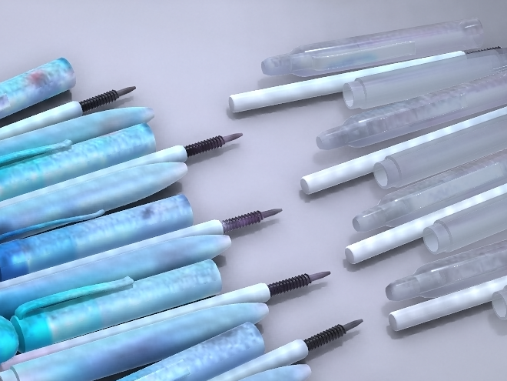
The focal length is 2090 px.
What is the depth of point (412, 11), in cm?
75.2
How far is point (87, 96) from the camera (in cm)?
70.6
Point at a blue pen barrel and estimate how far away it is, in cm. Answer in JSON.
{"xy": [89, 362], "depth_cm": 60.9}
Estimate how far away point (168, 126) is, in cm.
69.9
